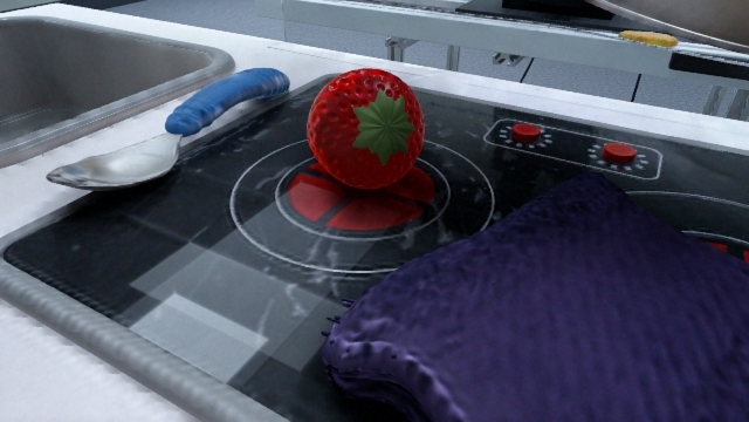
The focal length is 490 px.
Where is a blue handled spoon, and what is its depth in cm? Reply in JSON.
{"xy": [163, 157], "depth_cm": 18.6}
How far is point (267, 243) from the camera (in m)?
0.148
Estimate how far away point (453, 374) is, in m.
0.091
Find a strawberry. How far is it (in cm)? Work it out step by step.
Location: (358, 147)
Edge pixels: (325, 86), (409, 169)
Span in pixels = sqrt((409 - 325)**2 + (169 - 86)**2) = 118 px
Actual span ~ 3.8 cm
Distance from the camera = focal length * actual span / span in pixels = 490 * 3.8 / 118 = 15.8 cm
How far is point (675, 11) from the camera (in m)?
0.102
